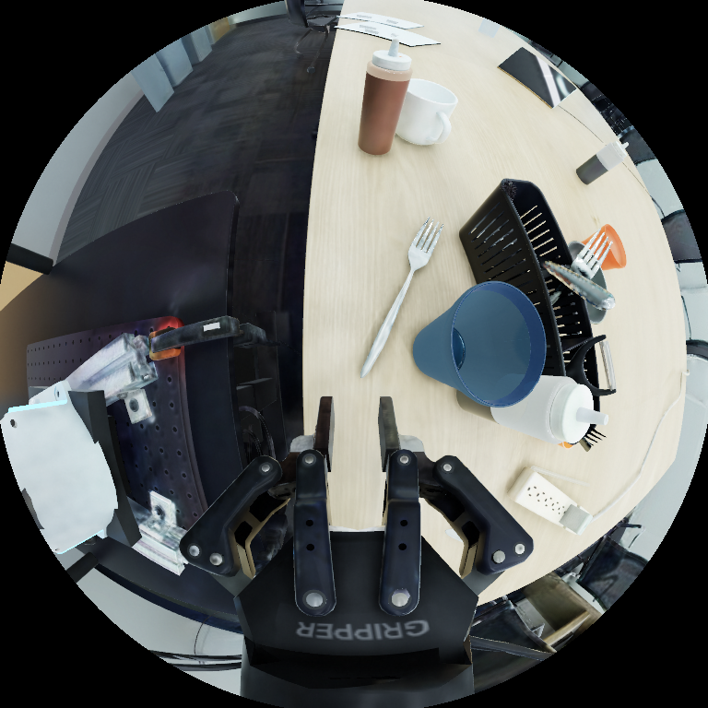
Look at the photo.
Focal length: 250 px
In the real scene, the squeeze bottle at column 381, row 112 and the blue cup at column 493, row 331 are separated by 27 cm, point to point.
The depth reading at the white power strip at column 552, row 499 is 24 cm.
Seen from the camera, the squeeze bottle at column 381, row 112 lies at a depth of 19 cm.
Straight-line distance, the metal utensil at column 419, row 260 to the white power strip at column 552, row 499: 40 cm.
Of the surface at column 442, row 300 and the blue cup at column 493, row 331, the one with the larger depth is the surface at column 442, row 300.
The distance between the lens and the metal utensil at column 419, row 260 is 26 cm.
